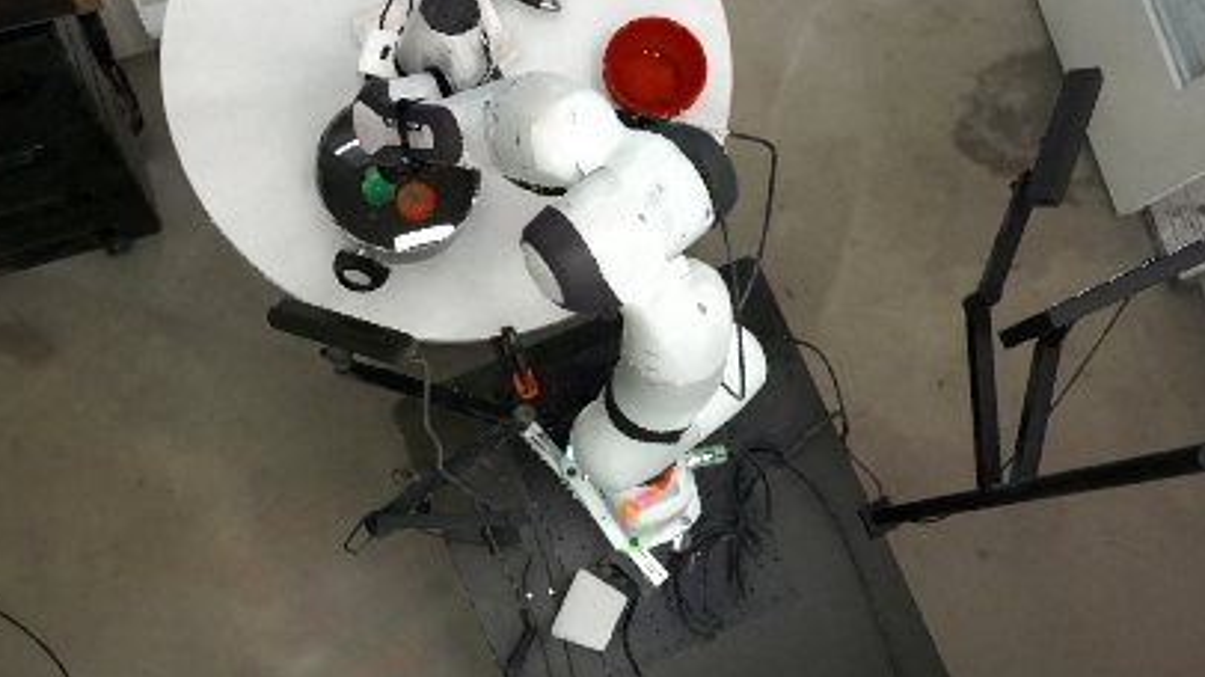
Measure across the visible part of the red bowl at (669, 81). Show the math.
Real span ≈ 16.1 cm
Edge pixels: (603, 65), (705, 65)
Span in pixels = 705 − 603 = 102 px
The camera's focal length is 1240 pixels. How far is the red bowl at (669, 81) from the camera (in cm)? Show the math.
Depth = focal length × real span / span in pixels = 1240 × 16.1 / 102 = 195.7 cm
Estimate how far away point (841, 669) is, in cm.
181.4
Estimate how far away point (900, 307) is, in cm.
274.8
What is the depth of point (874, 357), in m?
2.729
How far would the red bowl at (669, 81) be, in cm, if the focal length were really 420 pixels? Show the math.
Depth = focal length × real span / span in pixels = 420 × 16.1 / 102 = 66.3 cm
